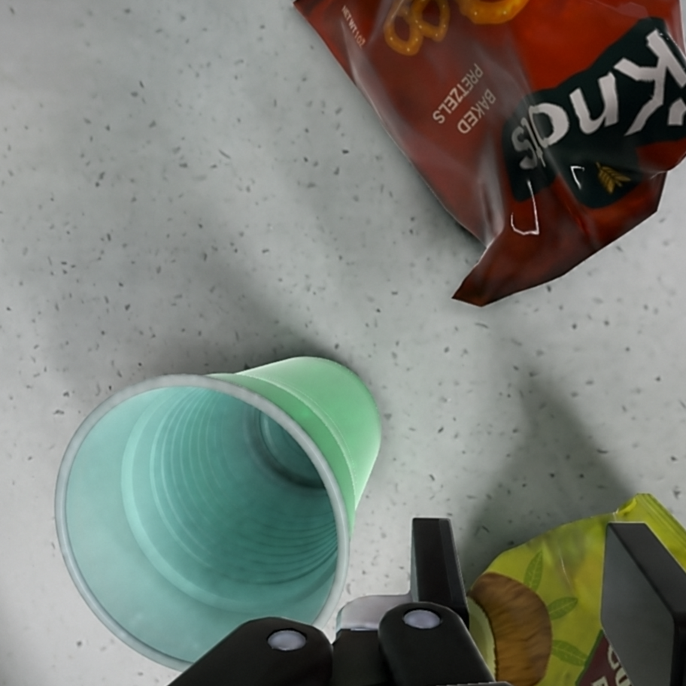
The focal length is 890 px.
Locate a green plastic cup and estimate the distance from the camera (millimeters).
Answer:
[150,476], 307 millimeters

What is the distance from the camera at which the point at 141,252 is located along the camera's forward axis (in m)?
0.375

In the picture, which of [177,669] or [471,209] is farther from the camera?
[471,209]

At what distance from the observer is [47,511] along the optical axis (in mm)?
411

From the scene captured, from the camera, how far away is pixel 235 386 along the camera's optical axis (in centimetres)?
24.4

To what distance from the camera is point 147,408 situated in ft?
0.939

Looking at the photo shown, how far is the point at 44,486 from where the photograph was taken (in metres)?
0.409

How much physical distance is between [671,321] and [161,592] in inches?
7.97

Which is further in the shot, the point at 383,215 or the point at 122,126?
the point at 122,126

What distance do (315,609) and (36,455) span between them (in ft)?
0.653

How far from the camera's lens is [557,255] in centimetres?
27.8

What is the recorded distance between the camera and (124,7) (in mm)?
357

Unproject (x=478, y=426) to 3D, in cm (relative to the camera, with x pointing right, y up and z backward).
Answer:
(5.3, -3.3, -34.9)

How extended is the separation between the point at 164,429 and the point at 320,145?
0.125 meters

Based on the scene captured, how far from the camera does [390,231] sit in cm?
34.5

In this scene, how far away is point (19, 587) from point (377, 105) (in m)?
0.282

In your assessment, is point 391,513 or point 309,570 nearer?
point 309,570

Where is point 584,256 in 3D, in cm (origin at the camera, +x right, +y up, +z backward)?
(7.3, 2.6, -26.9)
